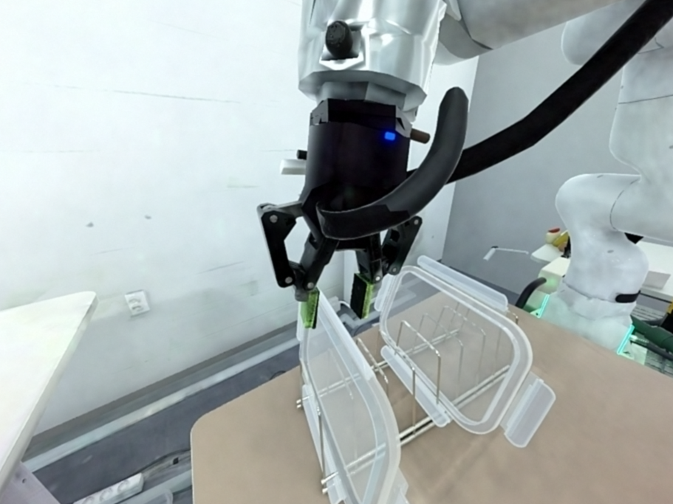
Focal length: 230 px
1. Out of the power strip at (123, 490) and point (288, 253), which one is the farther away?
point (288, 253)
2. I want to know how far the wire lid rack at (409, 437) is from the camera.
about 275 mm
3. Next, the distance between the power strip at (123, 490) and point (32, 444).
about 570 mm
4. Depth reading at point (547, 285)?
about 740 mm
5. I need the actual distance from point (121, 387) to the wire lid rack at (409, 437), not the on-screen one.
about 1553 mm
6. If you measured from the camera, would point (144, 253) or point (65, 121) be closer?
point (65, 121)
